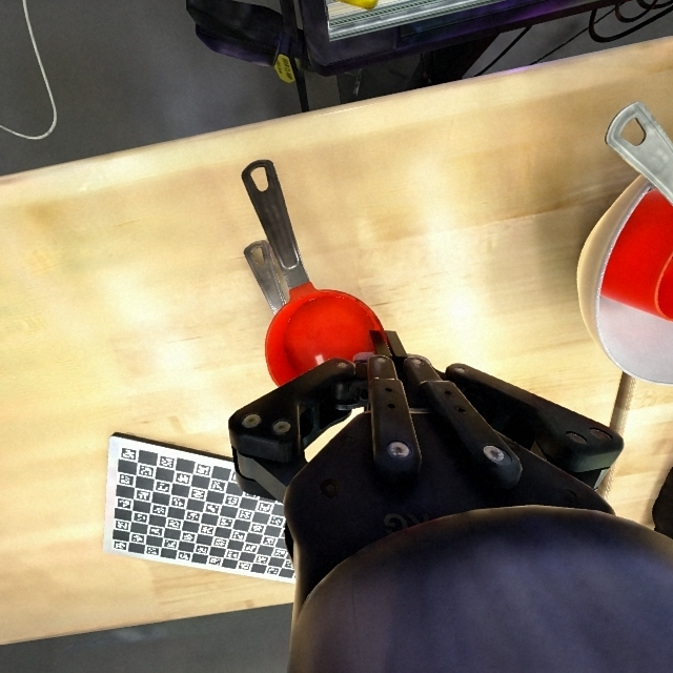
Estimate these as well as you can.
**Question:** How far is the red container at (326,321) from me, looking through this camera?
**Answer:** approximately 188 millimetres

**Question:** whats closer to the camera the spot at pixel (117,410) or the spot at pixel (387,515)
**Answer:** the spot at pixel (387,515)

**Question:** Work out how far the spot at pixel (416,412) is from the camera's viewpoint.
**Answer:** approximately 95 millimetres

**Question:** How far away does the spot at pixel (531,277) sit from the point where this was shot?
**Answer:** approximately 241 millimetres

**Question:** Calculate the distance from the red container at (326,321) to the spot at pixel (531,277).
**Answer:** approximately 195 millimetres

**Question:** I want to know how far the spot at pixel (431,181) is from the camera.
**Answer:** approximately 211 millimetres

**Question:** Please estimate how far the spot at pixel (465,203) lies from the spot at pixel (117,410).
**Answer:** approximately 385 millimetres

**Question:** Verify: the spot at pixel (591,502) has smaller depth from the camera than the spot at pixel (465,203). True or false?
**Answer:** true

